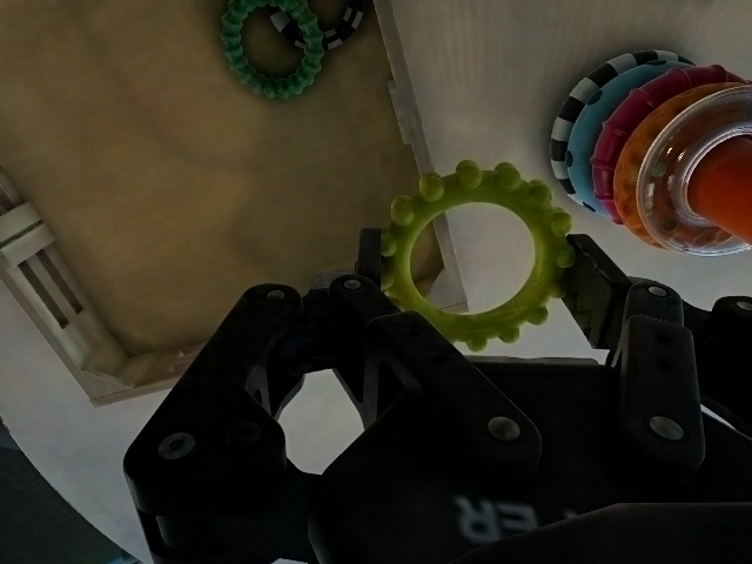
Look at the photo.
how far is the green ring at column 313, row 64 in front of gripper along the direction its pointing
In centimeters, please. Don't use digits.
Answer:
seventeen centimetres
What vertical correction in the tool frame aligns the tool tip with the clear ring at column 675, row 139? In centimeters, please. Don't use digits.
Answer:
up: two centimetres
Determine the vertical component, in the gripper camera image, of the green ring at column 313, row 64's offset from the gripper's pointing line. In centimeters, please. Don't use digits.
Answer:
up: four centimetres
displacement to the checkered ring at column 356, row 11, fingertip origin, gripper axes
In centimeters, please. Don't use digits.
Answer:
left: five centimetres; up: seven centimetres; forward: eighteen centimetres
How much do the fingers need to go left or right to get in line with the clear ring at column 675, row 139? In centimeters, please. Don't use digits.
Answer:
right: ten centimetres
What side-to-side motion aligns the claw with the green ring at column 313, row 64? In centimeters, please. Don't use digits.
Answer:
left: seven centimetres
If the gripper moves 5 centimetres in the direction it points, is it still short of the clear ring at column 675, row 139, or not? Return a boolean.
Answer:
true
